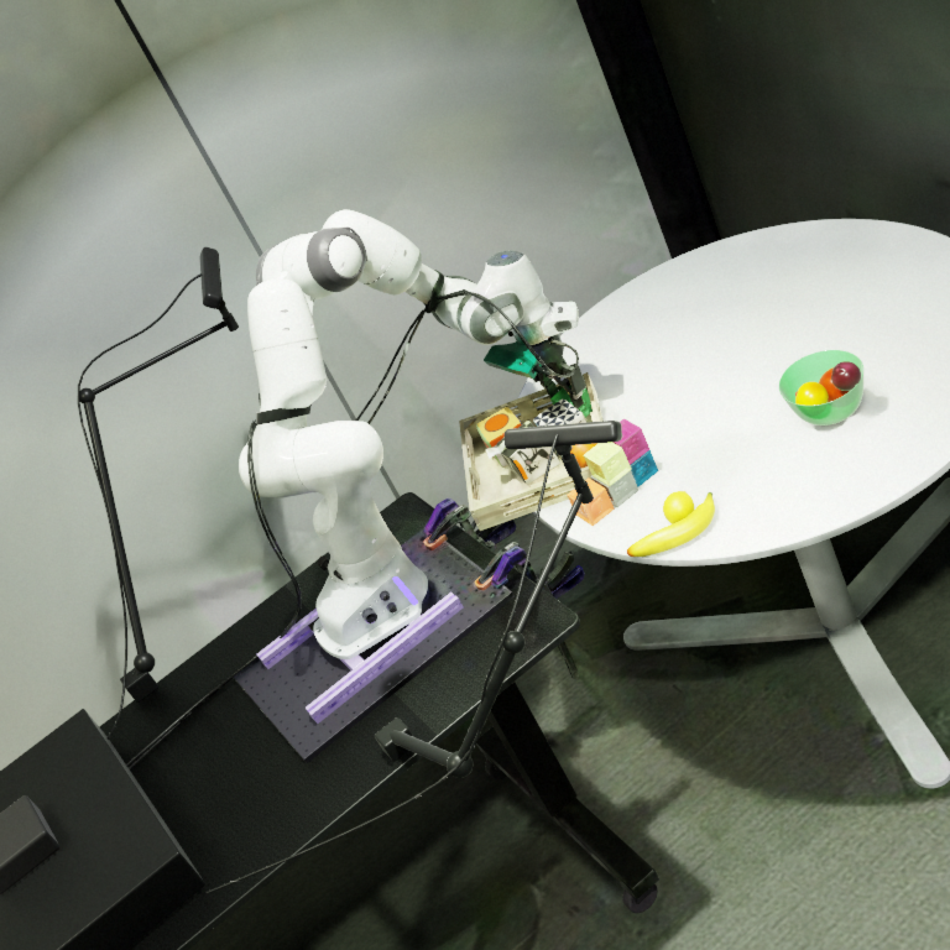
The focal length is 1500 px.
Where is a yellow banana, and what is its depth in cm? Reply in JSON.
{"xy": [651, 543], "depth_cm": 258.9}
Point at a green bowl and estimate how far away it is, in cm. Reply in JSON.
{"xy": [821, 361], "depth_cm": 272.4}
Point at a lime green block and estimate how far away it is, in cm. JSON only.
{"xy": [615, 465], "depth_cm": 269.7}
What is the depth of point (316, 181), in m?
3.367
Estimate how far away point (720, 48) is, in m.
3.505
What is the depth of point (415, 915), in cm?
316.2
